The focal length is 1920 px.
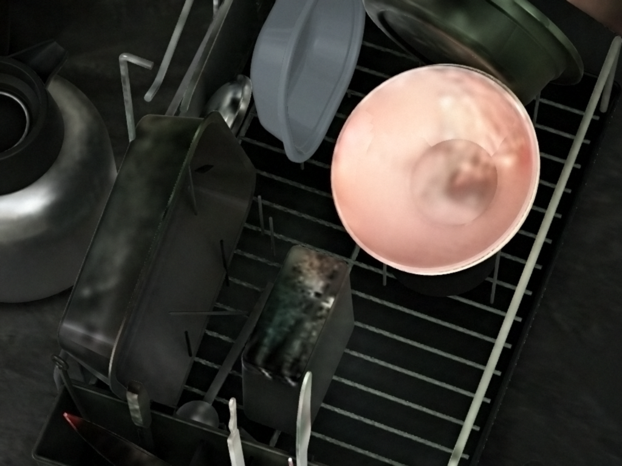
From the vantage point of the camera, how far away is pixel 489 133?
1364mm

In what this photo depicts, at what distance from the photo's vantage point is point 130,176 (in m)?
1.270

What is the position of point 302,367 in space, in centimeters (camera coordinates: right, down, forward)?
(-0.6, 9.1, 129.7)

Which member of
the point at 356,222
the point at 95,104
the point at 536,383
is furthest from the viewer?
the point at 95,104

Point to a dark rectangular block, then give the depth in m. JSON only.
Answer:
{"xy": [318, 309], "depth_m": 1.316}

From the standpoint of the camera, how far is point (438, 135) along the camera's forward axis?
4.535 feet

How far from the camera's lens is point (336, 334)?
1.361 m

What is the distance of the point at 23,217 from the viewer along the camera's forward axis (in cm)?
139.5

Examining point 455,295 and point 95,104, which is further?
point 95,104

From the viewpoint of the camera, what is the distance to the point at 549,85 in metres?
1.546

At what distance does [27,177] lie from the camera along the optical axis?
1.387 m

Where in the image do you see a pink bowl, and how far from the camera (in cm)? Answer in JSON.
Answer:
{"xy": [475, 164], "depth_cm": 137.2}

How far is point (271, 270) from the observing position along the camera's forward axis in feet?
4.836

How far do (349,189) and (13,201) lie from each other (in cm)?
24.4

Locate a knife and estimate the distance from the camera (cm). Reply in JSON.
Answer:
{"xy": [107, 442], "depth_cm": 119.7}

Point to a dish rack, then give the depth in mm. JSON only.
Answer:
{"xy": [613, 51], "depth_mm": 1402}

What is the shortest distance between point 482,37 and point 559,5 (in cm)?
24.7

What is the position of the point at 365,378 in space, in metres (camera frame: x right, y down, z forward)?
(0.040, 0.108, 1.431)

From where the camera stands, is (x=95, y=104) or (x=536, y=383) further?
(x=95, y=104)

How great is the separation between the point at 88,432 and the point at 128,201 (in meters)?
0.166

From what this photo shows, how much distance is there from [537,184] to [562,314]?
0.198m

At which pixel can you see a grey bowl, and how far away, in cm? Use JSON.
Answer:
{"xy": [317, 43], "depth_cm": 150.1}
